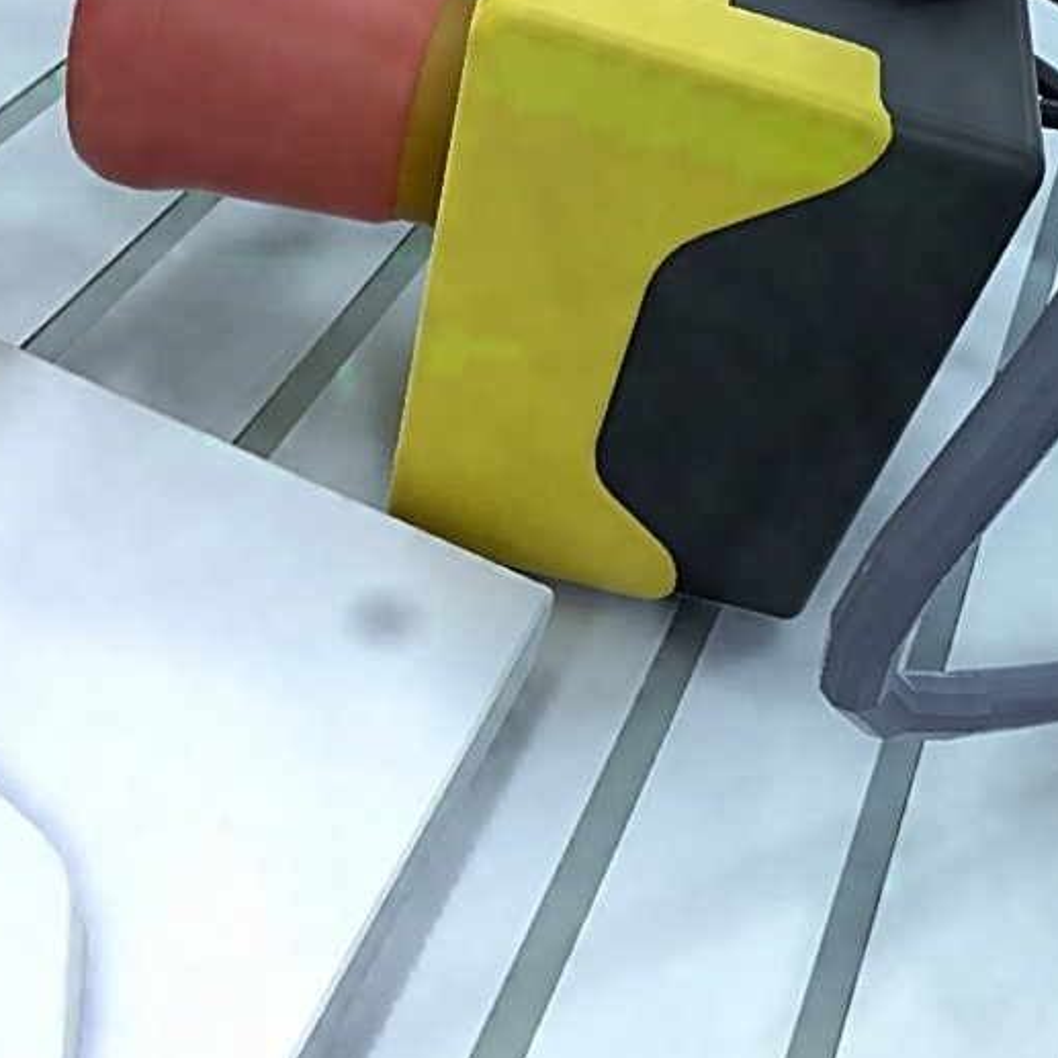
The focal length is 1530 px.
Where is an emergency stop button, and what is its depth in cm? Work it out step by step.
Location: (672, 254)
Endpoints: (67, 46), (1041, 120)
Span in the image = sqrt((1041 - 67)**2 + (120 - 46)**2) = 977 px
Actual span ~ 10.1 cm
Depth = focal length * actual span / span in the image = 1530 * 10.1 / 977 = 15.8 cm
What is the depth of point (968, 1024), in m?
0.168
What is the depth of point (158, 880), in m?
0.140
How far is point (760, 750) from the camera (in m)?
0.184
